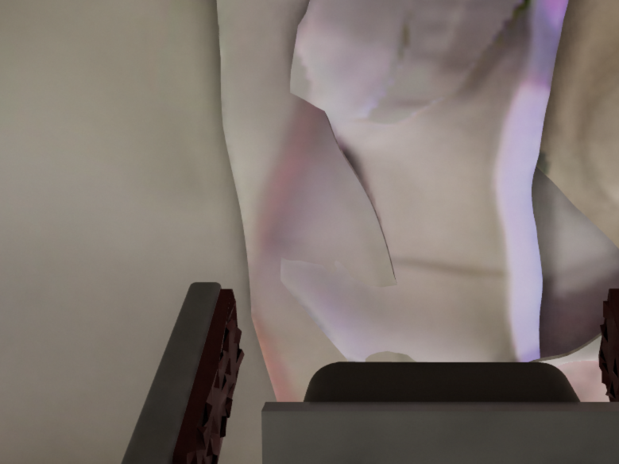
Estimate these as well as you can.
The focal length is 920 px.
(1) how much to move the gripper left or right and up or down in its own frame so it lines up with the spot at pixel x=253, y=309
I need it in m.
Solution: 0.035 left, 0.016 down
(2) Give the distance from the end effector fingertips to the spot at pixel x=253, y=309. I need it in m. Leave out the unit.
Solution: 0.046
